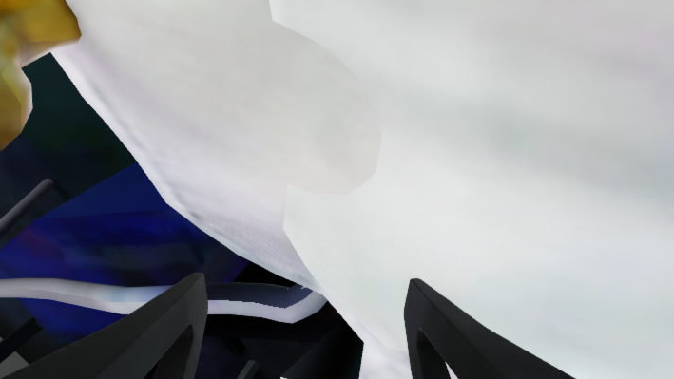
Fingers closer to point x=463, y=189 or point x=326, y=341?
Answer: Point x=463, y=189.
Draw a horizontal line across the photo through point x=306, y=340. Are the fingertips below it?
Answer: No.
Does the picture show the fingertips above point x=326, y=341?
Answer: Yes.
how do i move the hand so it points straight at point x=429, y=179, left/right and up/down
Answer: Right 0.042 metres, then up 0.020 metres.
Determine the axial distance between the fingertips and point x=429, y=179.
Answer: 0.035 metres.
